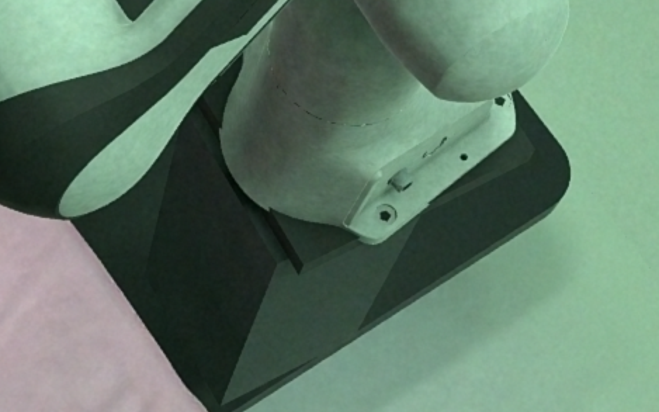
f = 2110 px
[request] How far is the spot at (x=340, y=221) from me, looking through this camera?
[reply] about 5.0ft
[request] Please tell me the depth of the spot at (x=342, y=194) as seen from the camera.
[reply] about 4.9ft
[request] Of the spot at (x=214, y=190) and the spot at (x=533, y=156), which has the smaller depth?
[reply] the spot at (x=214, y=190)
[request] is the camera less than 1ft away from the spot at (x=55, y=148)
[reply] no
